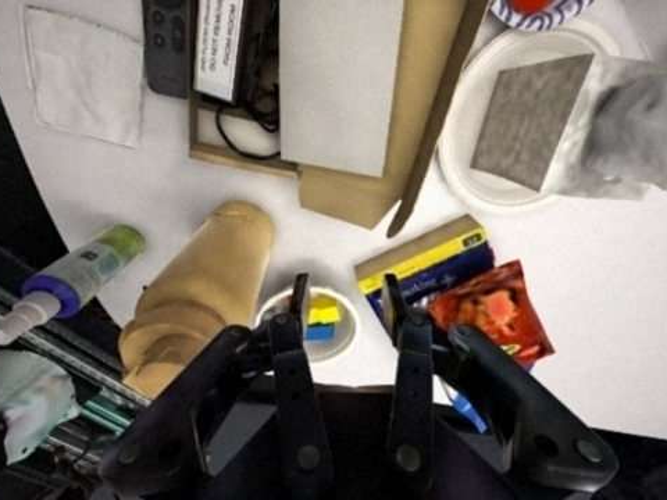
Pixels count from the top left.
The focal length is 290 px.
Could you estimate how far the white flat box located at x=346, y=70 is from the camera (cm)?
28.0cm.
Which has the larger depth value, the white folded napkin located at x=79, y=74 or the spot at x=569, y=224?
The spot at x=569, y=224.
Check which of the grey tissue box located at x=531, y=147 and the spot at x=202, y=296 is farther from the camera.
The grey tissue box located at x=531, y=147.
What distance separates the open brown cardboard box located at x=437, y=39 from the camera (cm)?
26.0cm.
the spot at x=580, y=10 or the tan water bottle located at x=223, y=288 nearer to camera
The tan water bottle located at x=223, y=288.
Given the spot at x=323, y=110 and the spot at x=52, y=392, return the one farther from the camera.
The spot at x=52, y=392.
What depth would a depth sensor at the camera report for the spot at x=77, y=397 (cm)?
48.0cm.
